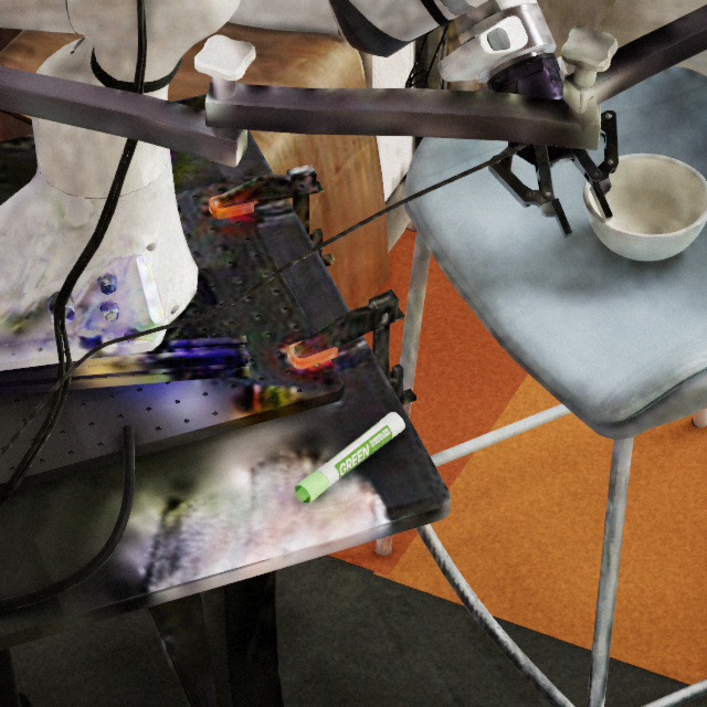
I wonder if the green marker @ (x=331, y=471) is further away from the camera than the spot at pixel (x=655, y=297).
No
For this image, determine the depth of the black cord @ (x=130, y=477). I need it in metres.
1.94
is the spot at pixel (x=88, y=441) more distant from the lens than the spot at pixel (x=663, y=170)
No
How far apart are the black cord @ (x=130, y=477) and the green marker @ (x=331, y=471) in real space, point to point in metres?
0.16
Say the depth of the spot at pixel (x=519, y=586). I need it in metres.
2.91
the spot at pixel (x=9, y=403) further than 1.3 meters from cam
Yes
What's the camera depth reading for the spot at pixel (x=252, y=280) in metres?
2.14
